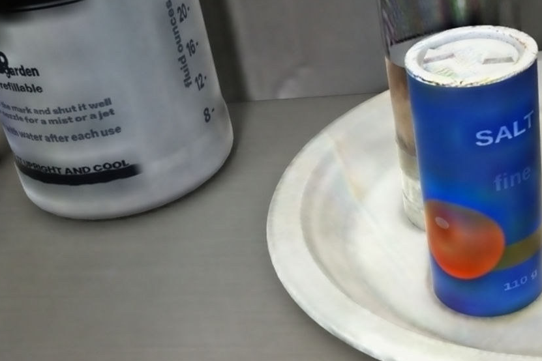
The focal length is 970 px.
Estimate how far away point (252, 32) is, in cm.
48.2
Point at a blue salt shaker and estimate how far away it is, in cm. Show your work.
Pixel: (497, 141)
Endpoints: (470, 26), (480, 316)
Apparent size = sqrt((480 - 470)**2 + (316 - 26)**2) = 290 px
True size ~ 9.6 cm
Depth = focal length * true size / apparent size = 970 * 9.6 / 290 = 32.1 cm
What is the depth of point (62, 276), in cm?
39.7
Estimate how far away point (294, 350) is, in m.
0.337
